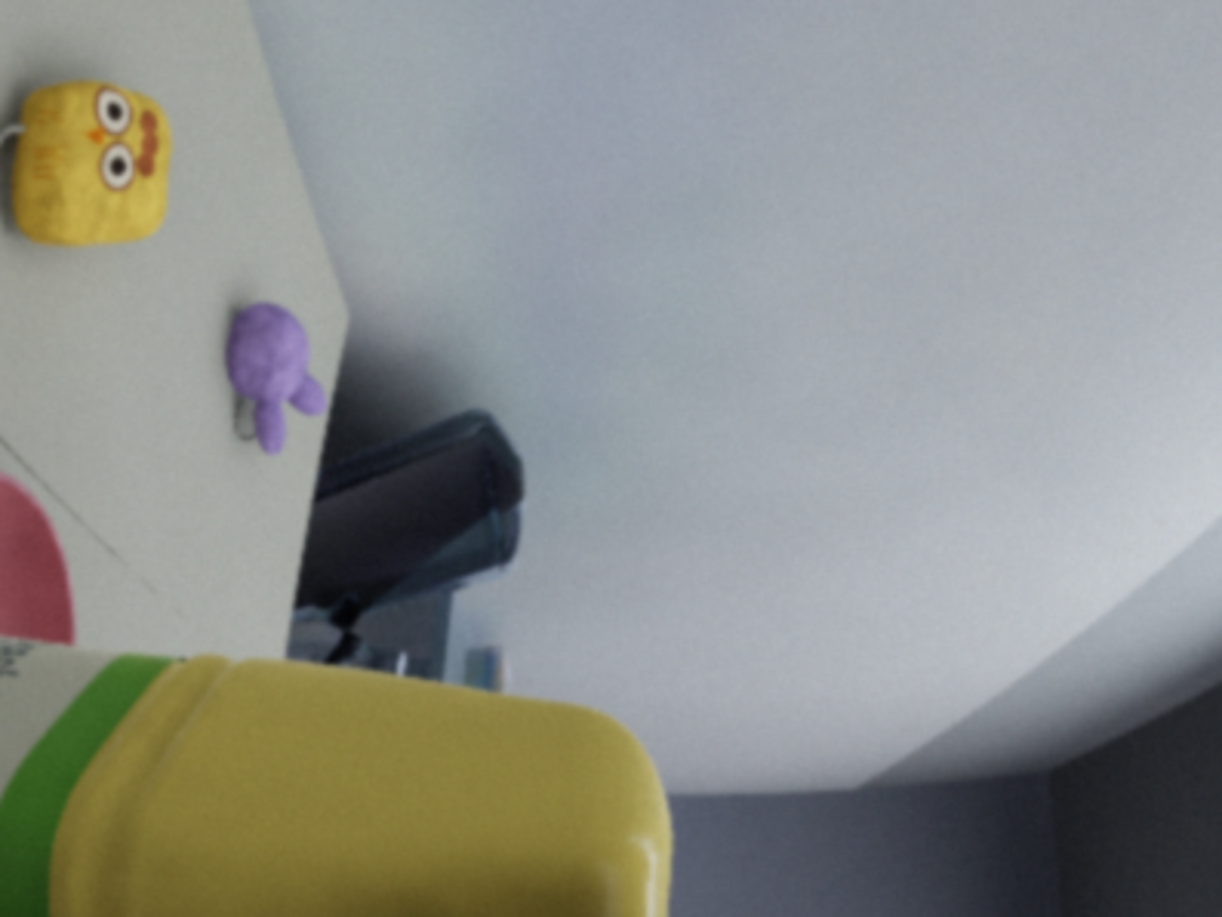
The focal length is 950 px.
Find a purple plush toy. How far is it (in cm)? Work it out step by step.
Location: (272, 358)
Edge pixels: (264, 301), (283, 439)
Span in pixels = √((283 − 264)² + (439 − 301)²) = 139 px
Actual span ≈ 9.8 cm
Depth = focal length × actual span ÷ span in pixels = 950 × 9.8 ÷ 139 = 67.0 cm
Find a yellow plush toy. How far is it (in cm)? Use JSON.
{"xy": [115, 170], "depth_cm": 39.4}
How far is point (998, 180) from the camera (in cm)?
75.3
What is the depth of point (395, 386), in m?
1.053
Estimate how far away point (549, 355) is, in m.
0.991
